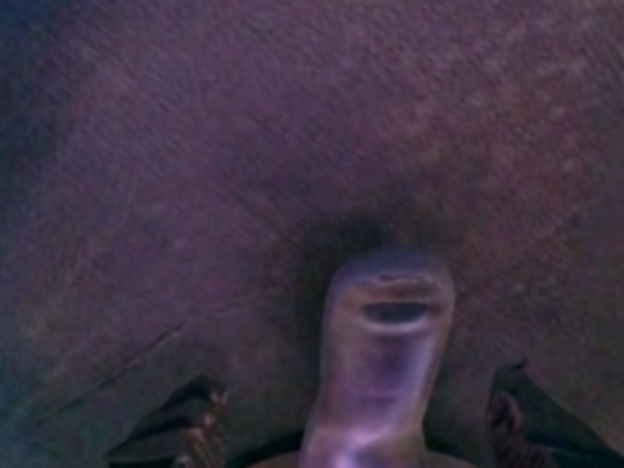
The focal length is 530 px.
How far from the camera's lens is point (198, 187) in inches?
4.39

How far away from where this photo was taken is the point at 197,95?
99 millimetres

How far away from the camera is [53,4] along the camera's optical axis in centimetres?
8.9

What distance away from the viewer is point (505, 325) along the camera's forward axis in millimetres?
131

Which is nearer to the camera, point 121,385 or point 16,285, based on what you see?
point 16,285

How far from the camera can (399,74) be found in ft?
0.311

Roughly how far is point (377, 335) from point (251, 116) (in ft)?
0.159

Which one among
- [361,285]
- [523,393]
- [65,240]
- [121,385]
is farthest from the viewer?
[121,385]

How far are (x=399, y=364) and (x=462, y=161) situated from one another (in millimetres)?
44

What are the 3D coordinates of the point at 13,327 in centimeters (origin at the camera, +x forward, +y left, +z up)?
(14.4, 9.2, -3.0)

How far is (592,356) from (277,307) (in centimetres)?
9.3

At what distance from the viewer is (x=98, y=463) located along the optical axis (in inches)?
7.48

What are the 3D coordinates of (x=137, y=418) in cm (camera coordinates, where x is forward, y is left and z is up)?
(16.6, 5.9, -6.3)

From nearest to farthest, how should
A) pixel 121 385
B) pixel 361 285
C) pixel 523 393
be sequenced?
1. pixel 361 285
2. pixel 523 393
3. pixel 121 385

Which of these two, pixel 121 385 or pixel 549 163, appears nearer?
pixel 549 163

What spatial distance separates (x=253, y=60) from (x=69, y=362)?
113 millimetres

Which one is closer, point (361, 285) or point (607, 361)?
point (361, 285)

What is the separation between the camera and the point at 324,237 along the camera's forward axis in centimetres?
11.7

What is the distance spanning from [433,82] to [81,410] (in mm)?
155

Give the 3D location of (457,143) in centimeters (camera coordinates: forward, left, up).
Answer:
(10.2, -2.9, 1.8)

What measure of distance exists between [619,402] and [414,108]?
129 millimetres

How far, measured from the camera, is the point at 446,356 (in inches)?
5.46

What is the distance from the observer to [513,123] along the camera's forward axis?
9.9 cm
